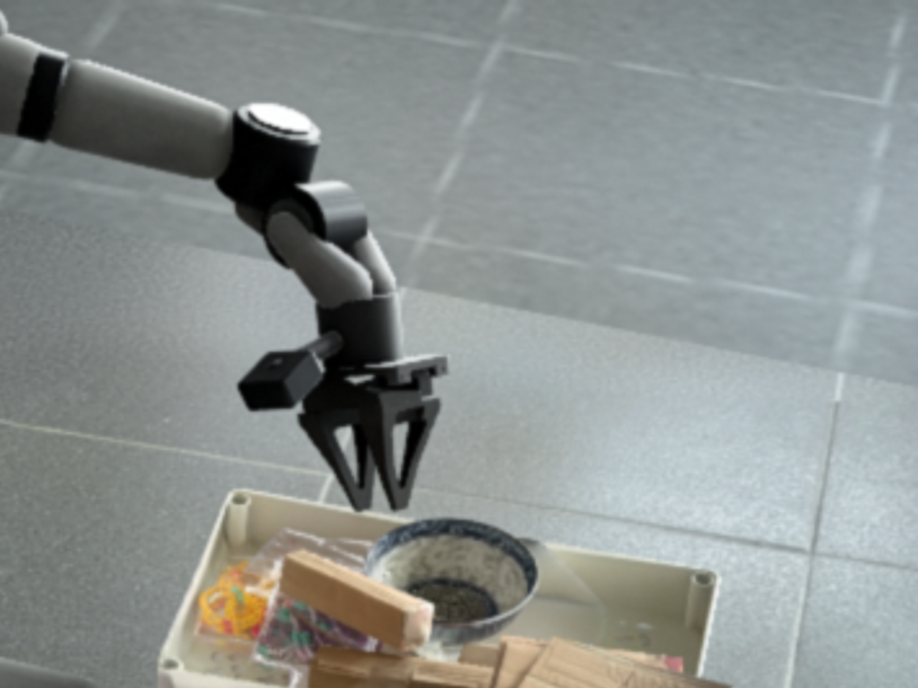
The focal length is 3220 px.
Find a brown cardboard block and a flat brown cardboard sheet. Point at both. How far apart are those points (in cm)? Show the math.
Brown cardboard block: pixel (352, 606), depth ≈ 213.5 cm
Flat brown cardboard sheet: pixel (515, 658), depth ≈ 202.5 cm
Offset across the image ≈ 10.4 cm
Depth offset = 213.5 - 202.5 = 11.0 cm
Straight-line distance = sqrt(offset across the image^2 + depth offset^2) = sqrt(10.4^2 + 11.0^2) = 15.1 cm
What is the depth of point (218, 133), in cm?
220.3
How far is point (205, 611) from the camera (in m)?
2.184
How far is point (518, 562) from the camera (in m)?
2.205
